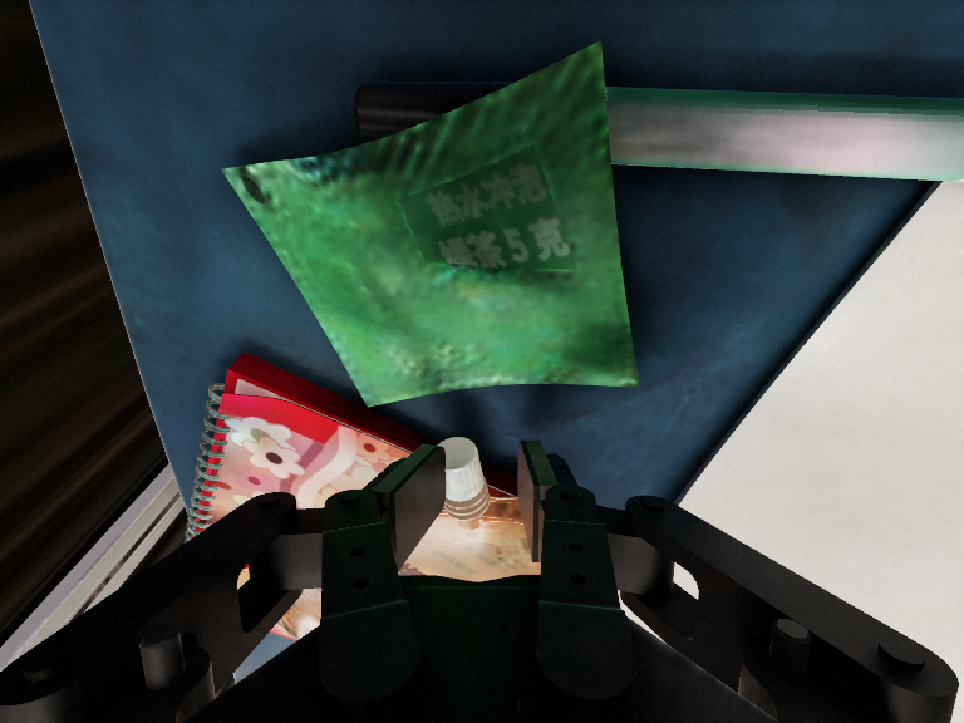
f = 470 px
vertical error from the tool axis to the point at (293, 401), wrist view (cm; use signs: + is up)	2.0
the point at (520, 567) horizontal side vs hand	right
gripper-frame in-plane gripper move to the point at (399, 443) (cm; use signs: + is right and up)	-2.9, 0.3
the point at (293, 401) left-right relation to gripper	left
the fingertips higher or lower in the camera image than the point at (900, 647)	higher
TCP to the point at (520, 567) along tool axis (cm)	2.8
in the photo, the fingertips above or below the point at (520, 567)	above
